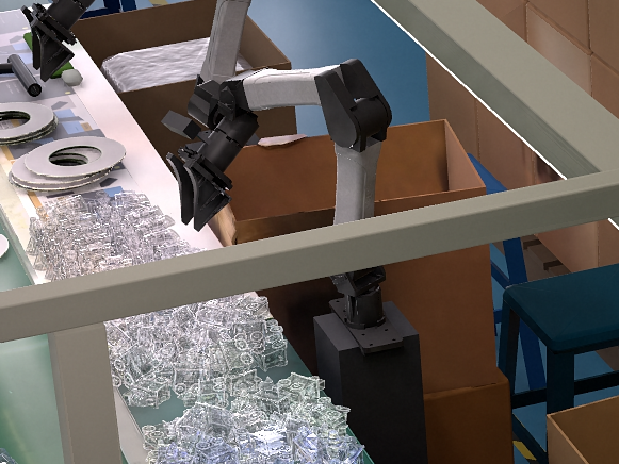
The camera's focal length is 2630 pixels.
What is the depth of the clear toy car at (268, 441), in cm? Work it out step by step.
True size ≈ 7.3 cm
Endpoints: (239, 452), (286, 435)
Size in the image = √((286 - 239)² + (452 - 435)²) = 50 px
Distance = focal length × true size / size in the image = 2630 × 7.3 / 50 = 384.0 cm
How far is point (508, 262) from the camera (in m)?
5.579
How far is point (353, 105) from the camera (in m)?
4.191
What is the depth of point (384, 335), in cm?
432.7
